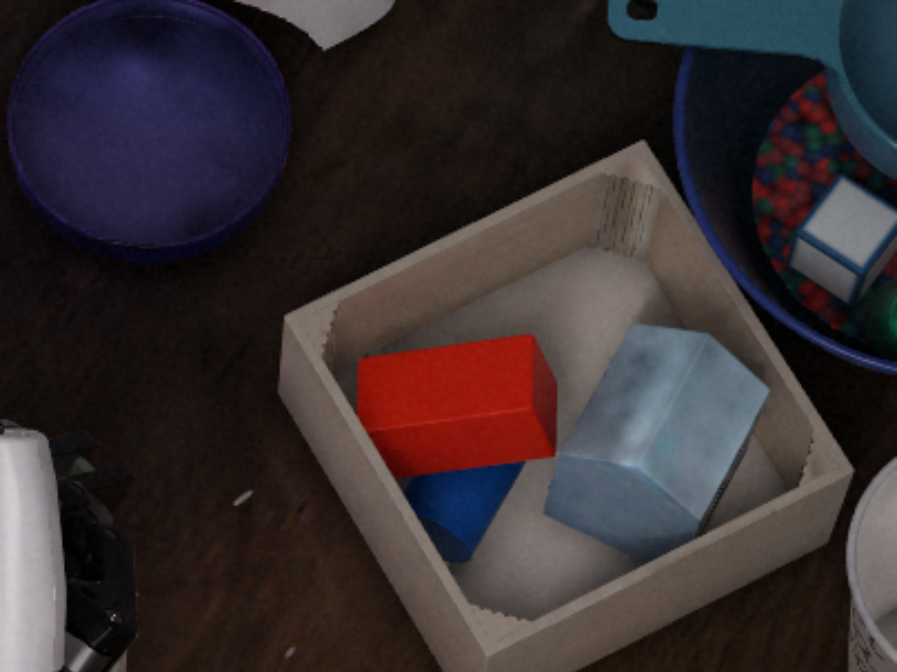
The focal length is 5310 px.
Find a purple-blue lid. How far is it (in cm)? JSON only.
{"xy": [183, 112], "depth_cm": 177.0}
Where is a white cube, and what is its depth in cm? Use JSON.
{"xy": [855, 233], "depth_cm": 170.9}
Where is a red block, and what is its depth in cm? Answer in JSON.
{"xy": [402, 404], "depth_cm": 166.9}
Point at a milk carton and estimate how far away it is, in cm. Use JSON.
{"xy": [671, 462], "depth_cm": 164.7}
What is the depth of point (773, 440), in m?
1.70
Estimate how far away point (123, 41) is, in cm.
178.1
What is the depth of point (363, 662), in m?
1.70
